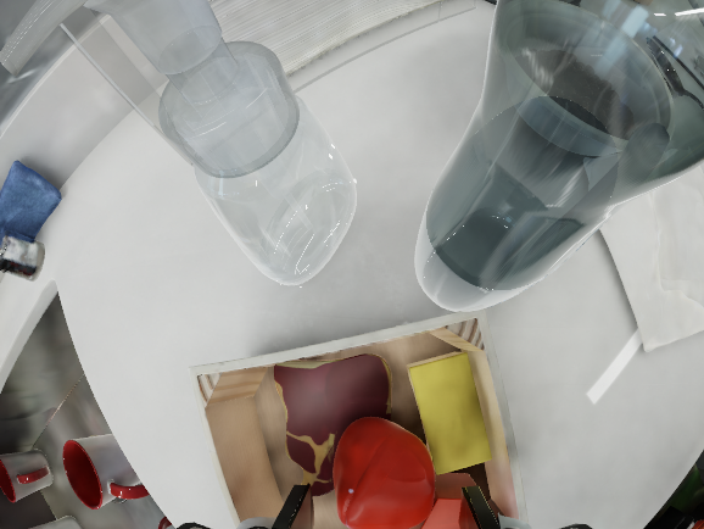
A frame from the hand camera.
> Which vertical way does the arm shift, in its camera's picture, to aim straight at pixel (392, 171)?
up
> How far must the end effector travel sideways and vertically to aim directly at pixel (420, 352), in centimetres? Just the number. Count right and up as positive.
[+1.8, +6.3]
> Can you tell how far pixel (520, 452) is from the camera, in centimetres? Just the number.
17.2
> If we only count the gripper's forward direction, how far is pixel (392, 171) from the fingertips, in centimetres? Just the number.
6.6
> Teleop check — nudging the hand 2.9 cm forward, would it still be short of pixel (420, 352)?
Yes.
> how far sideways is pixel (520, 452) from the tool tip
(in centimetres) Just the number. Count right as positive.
+8.2
